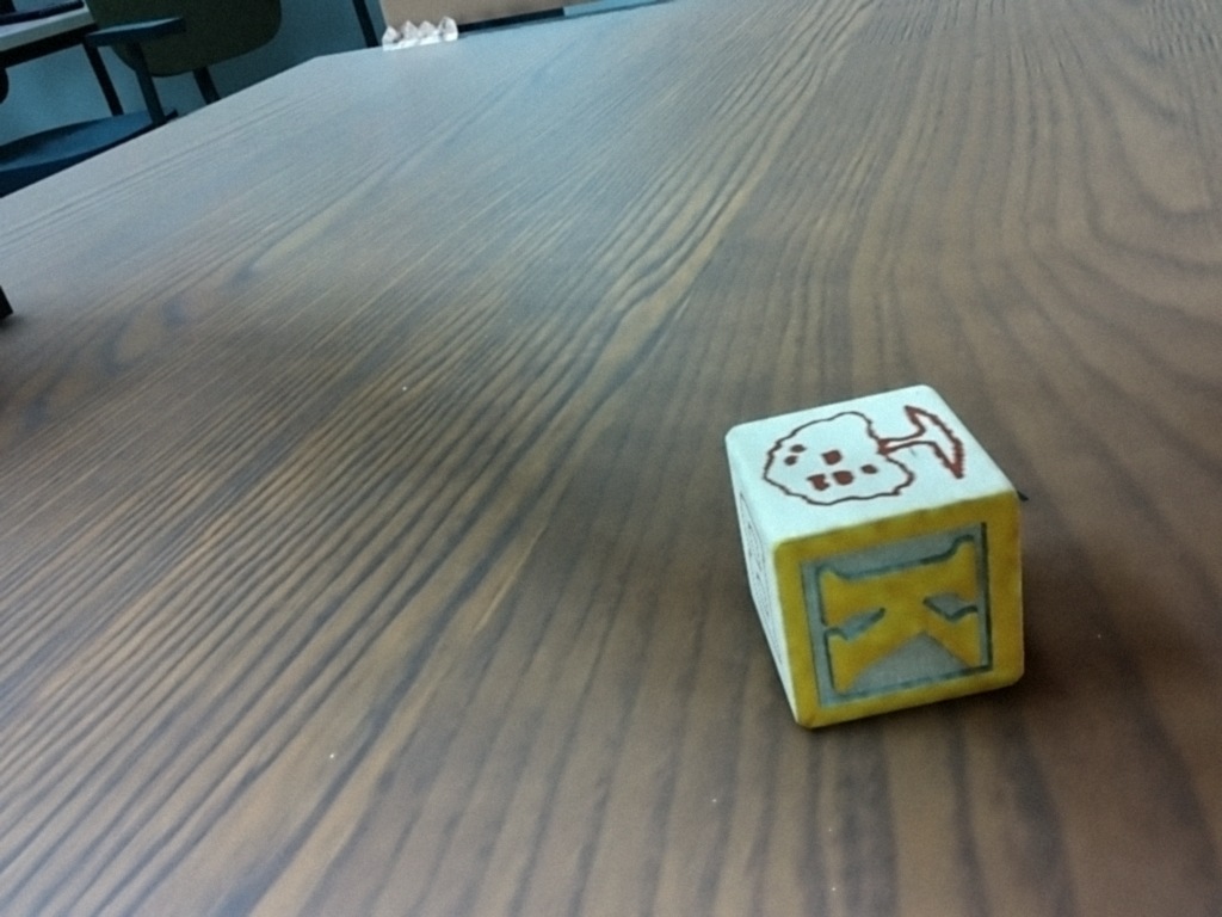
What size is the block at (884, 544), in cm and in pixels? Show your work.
Physical size: about 4.1 cm
Opposite edges: (853, 400), (919, 705)
Size in the image = sqrt((919 - 853)^2 + (705 - 400)^2) = 312 px
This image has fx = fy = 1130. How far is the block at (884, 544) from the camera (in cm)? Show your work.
Distance = focal length * physical size / size in the image = 1130 * 4.1 / 312 = 14.8 cm
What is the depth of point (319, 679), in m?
0.18
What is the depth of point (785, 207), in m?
0.33
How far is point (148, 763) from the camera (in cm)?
16.7
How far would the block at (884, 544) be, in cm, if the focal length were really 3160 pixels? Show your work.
Distance = focal length * physical size / size in the image = 3160 * 4.1 / 312 = 41.5 cm
